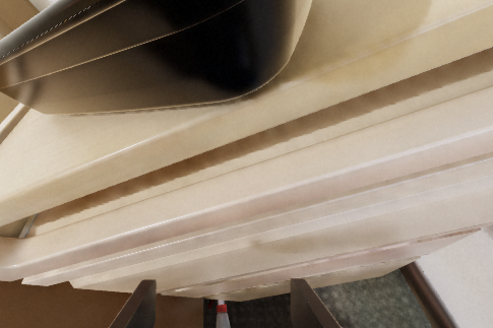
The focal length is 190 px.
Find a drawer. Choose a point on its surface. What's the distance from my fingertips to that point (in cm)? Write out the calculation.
Where the fingertips would meet: at (223, 291), depth ≈ 10.0 cm
Drawer: at (431, 243), depth ≈ 22.5 cm
Ahead = object depth - fingertip depth = 22.5 - 10.0 = 12.5 cm
Right of the fingertips ≈ 24.3 cm
Down from the fingertips ≈ 2.7 cm
Distance = √(ahead² + right² + down²) = √(12.5² + 24.3² + 2.7²) = 27.5 cm
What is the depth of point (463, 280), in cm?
35.4
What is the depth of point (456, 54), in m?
0.067
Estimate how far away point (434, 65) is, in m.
0.069
